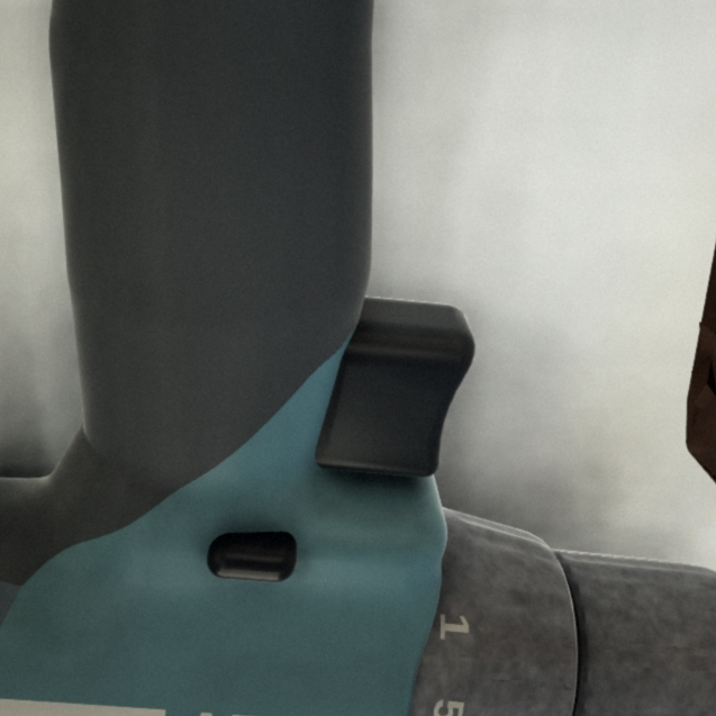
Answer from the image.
sideways and vertical correction to aim the gripper at point column 246, row 93 in centimeters?
=> right by 0.1 cm, then up by 1.5 cm
State whether point column 661, row 380 appears left or right of the gripper.
=> right
Up or down, going by the wrist camera, to point the end effector at point column 236, row 354?
=> down
If the end effector travels 10 cm straight along where it's pointed, does it stop short of point column 236, row 354? Reply YES or NO.
=> NO
how far ahead of the gripper tips is point column 246, row 93 along its axis
(in centimeters)
=> 4.9 cm
How far does point column 661, row 380 lie from the point of view of this shot in centimeters?
=> 22.0 cm
